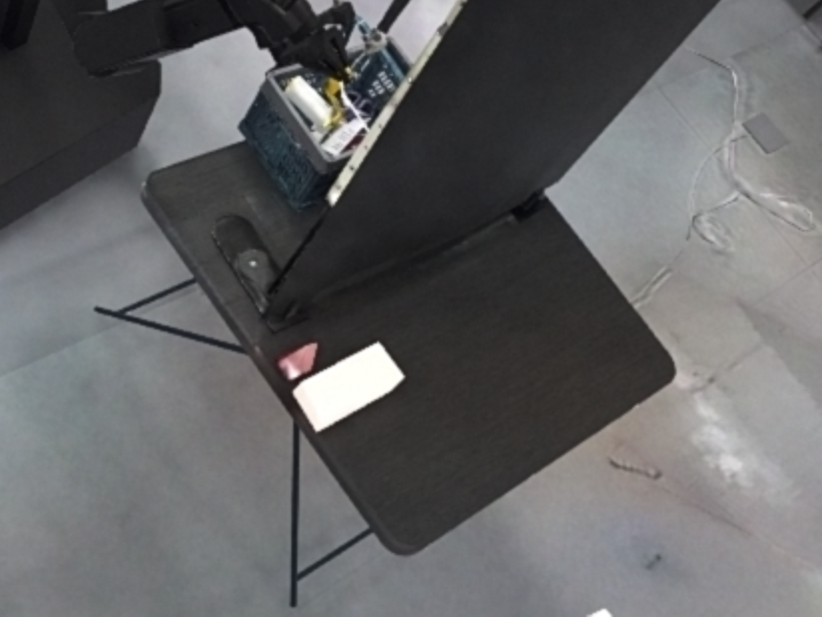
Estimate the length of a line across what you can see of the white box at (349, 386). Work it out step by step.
Physical span ≈ 7.8 cm
Edge pixels: (336, 363), (361, 407)
Span in pixels = sqrt((361 - 336)^2 + (407 - 363)^2) = 51 px
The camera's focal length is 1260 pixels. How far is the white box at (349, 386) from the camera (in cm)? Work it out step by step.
Distance = focal length * physical span / span in pixels = 1260 * 7.8 / 51 = 192.7 cm
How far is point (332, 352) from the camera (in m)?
2.059
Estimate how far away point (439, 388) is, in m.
2.103
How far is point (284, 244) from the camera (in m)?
2.143
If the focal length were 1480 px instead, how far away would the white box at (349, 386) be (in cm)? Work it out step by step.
Distance = focal length * physical span / span in pixels = 1480 * 7.8 / 51 = 226.4 cm
